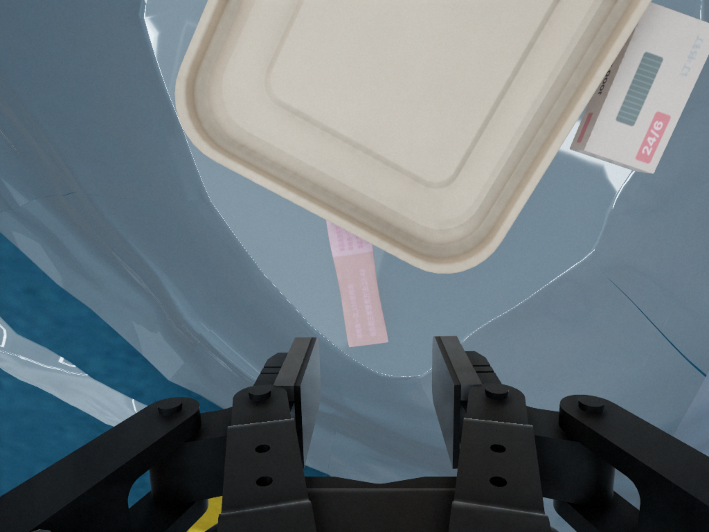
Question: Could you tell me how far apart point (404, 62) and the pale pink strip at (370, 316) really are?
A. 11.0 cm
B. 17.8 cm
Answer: A.

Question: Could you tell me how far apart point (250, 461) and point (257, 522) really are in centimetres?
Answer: 1.8 cm

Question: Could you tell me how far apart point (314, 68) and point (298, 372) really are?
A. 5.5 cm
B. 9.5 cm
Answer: B.

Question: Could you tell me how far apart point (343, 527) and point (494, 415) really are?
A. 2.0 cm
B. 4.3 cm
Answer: B.

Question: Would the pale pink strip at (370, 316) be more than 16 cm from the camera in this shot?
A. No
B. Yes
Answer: B.

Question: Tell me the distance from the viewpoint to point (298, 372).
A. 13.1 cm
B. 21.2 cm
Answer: A.

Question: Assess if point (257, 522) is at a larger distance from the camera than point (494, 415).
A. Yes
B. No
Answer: B.

